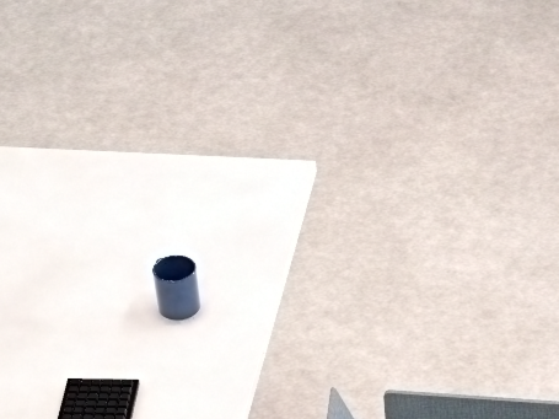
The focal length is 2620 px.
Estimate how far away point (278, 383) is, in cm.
578.4
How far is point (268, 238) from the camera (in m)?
4.988
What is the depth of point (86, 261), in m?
4.962
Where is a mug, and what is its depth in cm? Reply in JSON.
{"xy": [178, 297], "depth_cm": 477.6}
